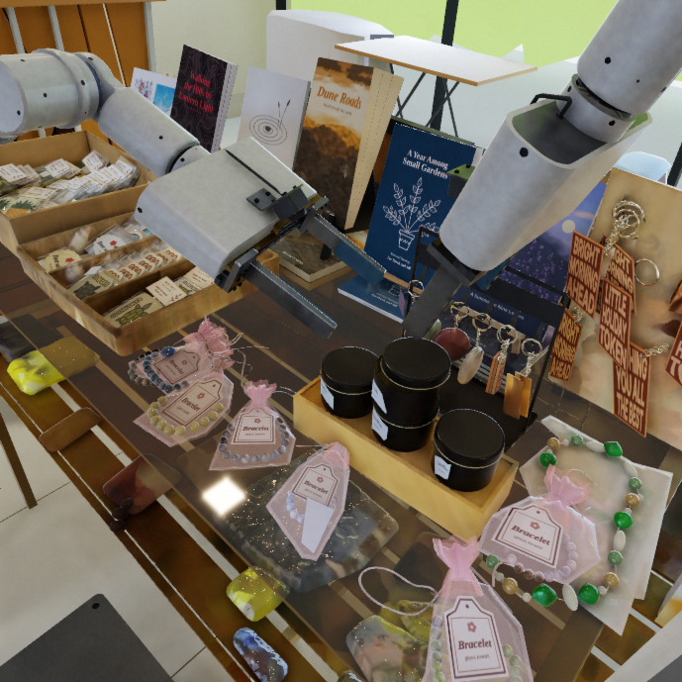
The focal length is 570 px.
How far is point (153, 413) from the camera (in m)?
0.62
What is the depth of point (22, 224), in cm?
84.0
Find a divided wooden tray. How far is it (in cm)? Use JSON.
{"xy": [136, 332], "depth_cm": 71.6}
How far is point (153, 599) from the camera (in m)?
1.31
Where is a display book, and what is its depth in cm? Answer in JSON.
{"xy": [371, 97], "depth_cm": 81.4}
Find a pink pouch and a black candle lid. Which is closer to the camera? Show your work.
Pink pouch: at (461, 661), depth ≈ 44.5 cm
Black candle lid: at (402, 362), depth ≈ 53.3 cm
Compare the depths: 44.5 < 53.3
Closer to the camera: pink pouch
